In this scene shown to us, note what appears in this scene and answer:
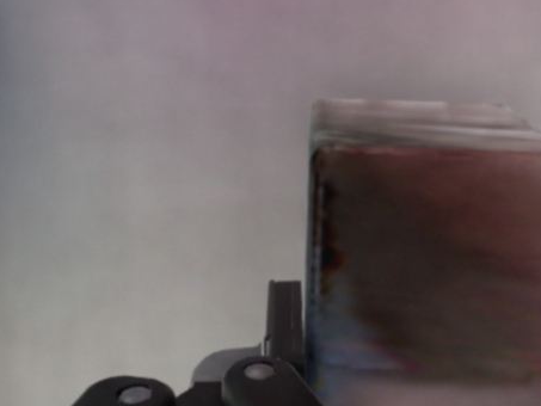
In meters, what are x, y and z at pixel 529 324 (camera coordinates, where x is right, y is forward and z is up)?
(0.046, 0.134, -0.022)

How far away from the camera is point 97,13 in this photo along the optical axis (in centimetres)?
21.7

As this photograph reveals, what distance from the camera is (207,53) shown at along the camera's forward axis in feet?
0.720

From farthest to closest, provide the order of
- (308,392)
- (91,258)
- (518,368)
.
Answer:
(91,258) → (518,368) → (308,392)

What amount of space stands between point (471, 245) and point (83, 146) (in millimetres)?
134

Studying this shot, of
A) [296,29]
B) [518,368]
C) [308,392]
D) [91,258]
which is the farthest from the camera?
[91,258]

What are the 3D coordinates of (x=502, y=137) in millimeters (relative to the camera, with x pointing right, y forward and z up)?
(42, 137, 12)

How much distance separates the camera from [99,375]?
252mm

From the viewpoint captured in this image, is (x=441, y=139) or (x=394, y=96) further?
(x=394, y=96)

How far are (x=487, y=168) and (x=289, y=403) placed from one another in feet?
0.163

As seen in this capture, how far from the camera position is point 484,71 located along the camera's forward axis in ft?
0.715

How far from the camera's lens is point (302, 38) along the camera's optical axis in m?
0.217

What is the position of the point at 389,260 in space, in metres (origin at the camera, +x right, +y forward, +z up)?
(0.020, 0.131, -0.010)

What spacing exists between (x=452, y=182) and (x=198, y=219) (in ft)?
0.392

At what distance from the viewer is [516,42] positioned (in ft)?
0.706

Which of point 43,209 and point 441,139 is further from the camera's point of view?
point 43,209

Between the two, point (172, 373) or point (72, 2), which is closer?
point (72, 2)

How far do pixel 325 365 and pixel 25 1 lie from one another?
13.8cm

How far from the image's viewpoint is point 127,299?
24.3cm

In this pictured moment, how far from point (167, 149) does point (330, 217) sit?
4.25 inches

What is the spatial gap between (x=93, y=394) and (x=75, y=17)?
0.431 feet

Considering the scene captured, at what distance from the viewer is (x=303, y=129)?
0.225 m

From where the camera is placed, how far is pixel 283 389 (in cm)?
11.6
